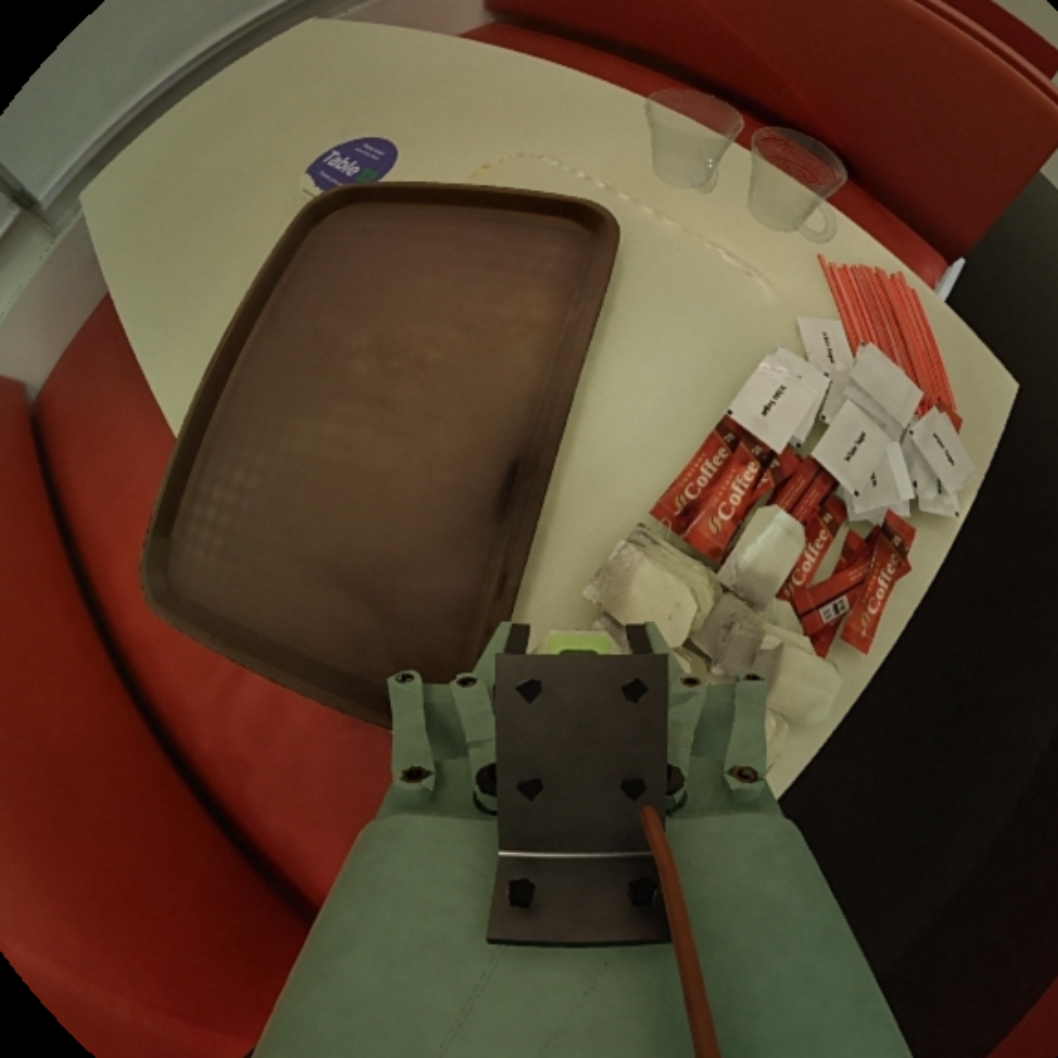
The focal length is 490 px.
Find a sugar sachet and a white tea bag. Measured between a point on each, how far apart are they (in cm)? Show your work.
Sugar sachet: at (956, 457), depth ≈ 28.4 cm
White tea bag: at (644, 584), depth ≈ 26.2 cm
Offset in the image plane ≈ 25.9 cm
Depth offset = 28.4 - 26.2 = 2.2 cm
Total distance = sqrt(offset in the image plane^2 + depth offset^2) = sqrt(25.9^2 + 2.2^2) = 26.0 cm
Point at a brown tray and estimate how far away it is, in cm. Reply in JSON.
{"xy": [349, 472], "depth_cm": 31.2}
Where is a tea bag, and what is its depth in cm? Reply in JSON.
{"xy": [793, 683], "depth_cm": 25.3}
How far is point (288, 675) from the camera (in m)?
0.270
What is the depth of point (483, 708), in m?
0.124
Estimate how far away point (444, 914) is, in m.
0.058
